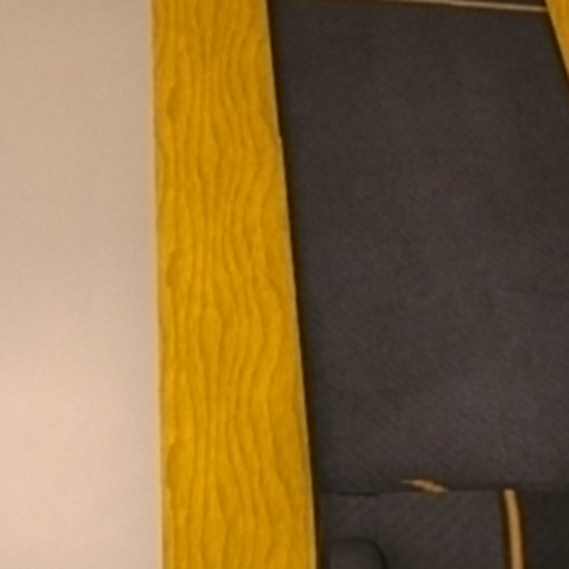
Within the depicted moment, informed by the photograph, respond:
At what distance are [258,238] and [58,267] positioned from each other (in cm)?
13.3

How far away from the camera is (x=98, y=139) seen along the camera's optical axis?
318 millimetres

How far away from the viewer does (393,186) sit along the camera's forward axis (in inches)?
7.91

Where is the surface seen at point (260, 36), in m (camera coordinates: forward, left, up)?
(0.234, 0.006, 0.084)

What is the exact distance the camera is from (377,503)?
111mm

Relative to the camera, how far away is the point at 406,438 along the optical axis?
149 mm

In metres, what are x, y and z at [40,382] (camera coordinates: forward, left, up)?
(0.251, 0.110, -0.050)

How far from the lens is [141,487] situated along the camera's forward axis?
0.229m

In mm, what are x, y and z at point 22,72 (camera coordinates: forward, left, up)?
(334, 132, 97)

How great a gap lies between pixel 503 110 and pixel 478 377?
11.0 cm

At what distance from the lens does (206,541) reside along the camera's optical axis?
0.142 meters

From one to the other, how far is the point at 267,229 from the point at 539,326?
9.8 centimetres

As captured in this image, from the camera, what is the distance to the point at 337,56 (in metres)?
0.227

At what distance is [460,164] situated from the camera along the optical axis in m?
0.208

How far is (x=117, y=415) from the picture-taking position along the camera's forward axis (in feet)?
0.805
